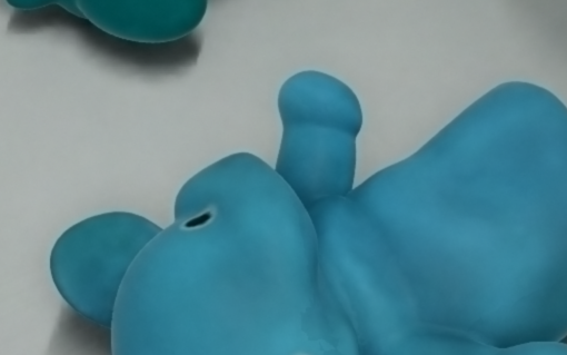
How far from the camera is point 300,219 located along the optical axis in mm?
182

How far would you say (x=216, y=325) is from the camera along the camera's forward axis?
173 mm

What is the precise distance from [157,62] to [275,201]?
0.10 meters

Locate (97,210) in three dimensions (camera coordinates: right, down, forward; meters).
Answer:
(-0.035, 0.006, 0.239)

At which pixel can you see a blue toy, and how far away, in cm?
(534,253), 18.9 cm

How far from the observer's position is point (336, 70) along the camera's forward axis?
0.26m

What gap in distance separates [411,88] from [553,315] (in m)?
0.08

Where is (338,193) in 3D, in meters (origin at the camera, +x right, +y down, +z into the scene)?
(0.009, 0.002, 0.202)

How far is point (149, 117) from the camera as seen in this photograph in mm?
257

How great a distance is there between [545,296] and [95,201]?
0.09 meters

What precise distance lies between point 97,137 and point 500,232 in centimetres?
9.6

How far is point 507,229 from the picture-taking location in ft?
0.63

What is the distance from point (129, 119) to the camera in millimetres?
257

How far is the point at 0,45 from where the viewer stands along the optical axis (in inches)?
10.96

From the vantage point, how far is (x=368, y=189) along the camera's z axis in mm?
200
